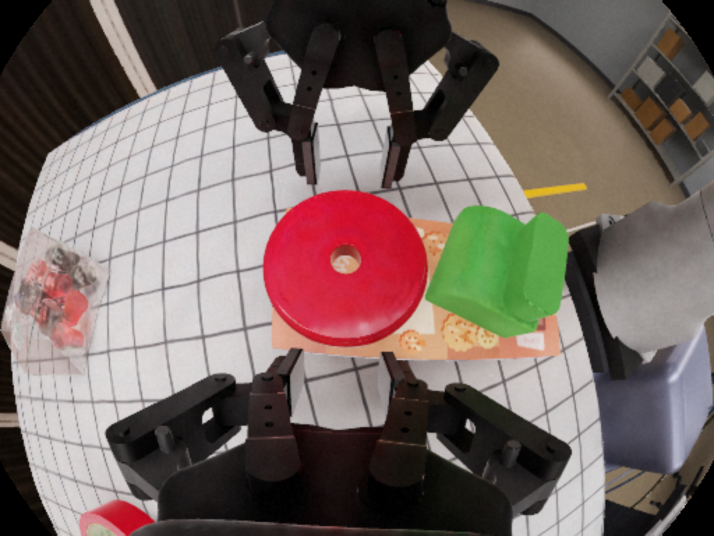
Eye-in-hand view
Tell me how far into the scene the spot at [155, 289] sits, measured from the camera.
[a] 5.7 centimetres [b] 8.7 centimetres [c] 20.5 centimetres [d] 13.4 centimetres
c
Of the red round disc seen at [377, 292] and the green toy block seen at [525, 288], which one is farther from the camera?
[a] the red round disc [b] the green toy block
a
Please report the distance between the lens and the spot at [283, 64].
[a] 14.5 centimetres [b] 31.3 centimetres
b
Quick one: the spot at [555, 384] nearer the lens than the spot at [135, 76]?
[a] Yes [b] No
a
Tell me the distance from the camera to the spot at [204, 334].
[a] 32.6 centimetres [b] 19.7 centimetres [c] 11.9 centimetres
b
Depth estimate for the spot at [110, 169], please.
[a] 44.2 centimetres [b] 24.7 centimetres [c] 141.7 centimetres [d] 79.2 centimetres
b
the depth at the spot at [123, 222]?
[a] 22.4 centimetres [b] 14.3 centimetres [c] 5.9 centimetres [d] 9.2 centimetres
a
